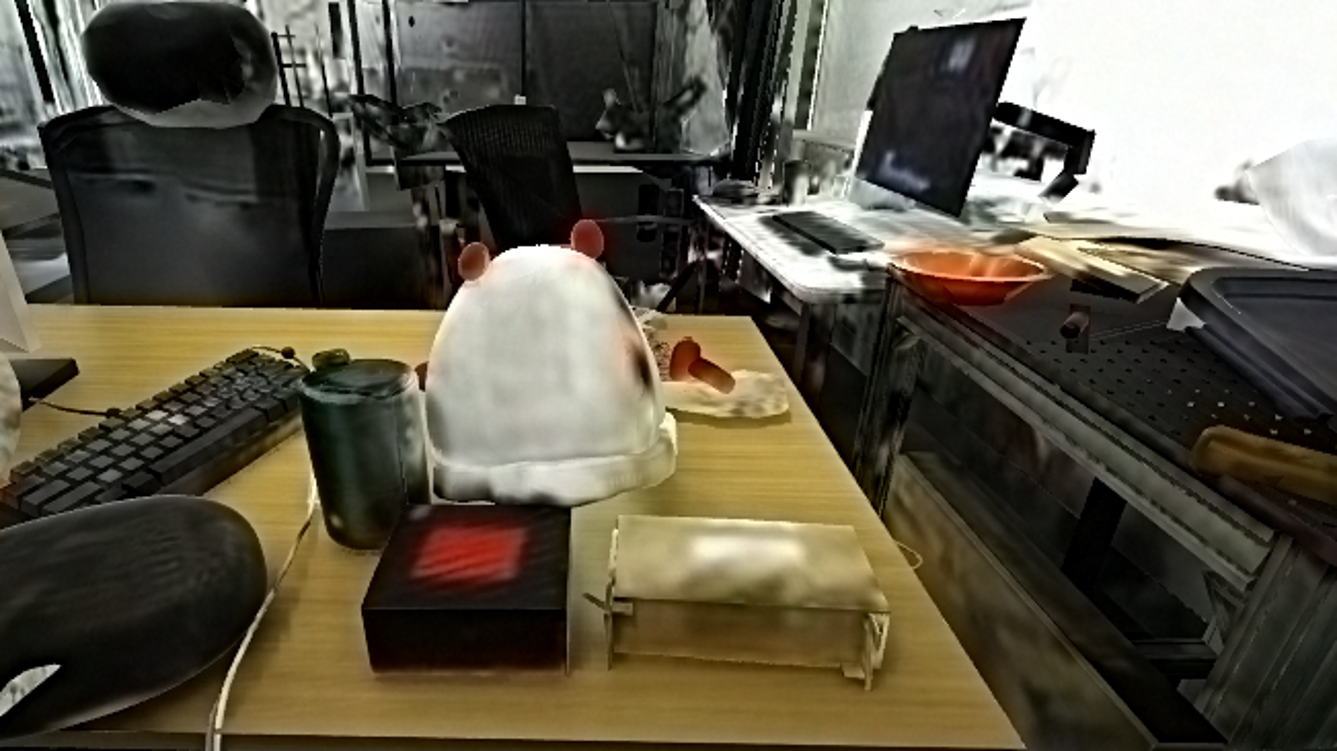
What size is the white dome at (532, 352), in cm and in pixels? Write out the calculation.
Real size ≈ 18.8 cm
Opposite edges: (511, 250), (565, 508)
Size in pixels = √((565 - 511)² + (508 - 250)²) = 264 px
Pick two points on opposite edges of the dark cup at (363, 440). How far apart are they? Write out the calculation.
Real size ≈ 14.1 cm
Opposite edges: (354, 359), (375, 549)
Size in pixels = √((375 - 354)² + (549 - 359)²) = 191 px
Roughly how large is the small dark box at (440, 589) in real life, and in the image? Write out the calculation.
Real size ≈ 11.9 cm
Opposite edges: (367, 588), (570, 591)
Size in pixels = √((570 - 367)² + (591 - 588)²) = 203 px
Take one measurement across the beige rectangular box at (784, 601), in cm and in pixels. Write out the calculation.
Real size ≈ 16.5 cm
Opposite edges: (606, 589), (890, 609)
Size in pixels = √((890 - 606)² + (609 - 589)²) = 285 px
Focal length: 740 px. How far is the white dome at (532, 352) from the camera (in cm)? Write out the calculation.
Distance = focal length · real size / size in pixels = 740 · 18.8 / 264 = 52.7 cm
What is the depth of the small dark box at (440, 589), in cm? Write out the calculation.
Distance = focal length · real size / size in pixels = 740 · 11.9 / 203 = 43.4 cm
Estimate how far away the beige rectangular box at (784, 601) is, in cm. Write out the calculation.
Distance = focal length · real size / size in pixels = 740 · 16.5 / 285 = 42.8 cm
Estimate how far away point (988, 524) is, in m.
0.751
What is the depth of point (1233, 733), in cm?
50.7
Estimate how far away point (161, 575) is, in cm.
41.5
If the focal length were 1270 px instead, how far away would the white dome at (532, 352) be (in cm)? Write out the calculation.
Distance = focal length · real size / size in pixels = 1270 · 18.8 / 264 = 90.4 cm
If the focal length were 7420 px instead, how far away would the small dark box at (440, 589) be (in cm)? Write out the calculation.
Distance = focal length · real size / size in pixels = 7420 · 11.9 / 203 = 435.0 cm
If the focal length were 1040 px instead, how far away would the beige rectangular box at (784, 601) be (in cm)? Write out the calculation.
Distance = focal length · real size / size in pixels = 1040 · 16.5 / 285 = 60.2 cm
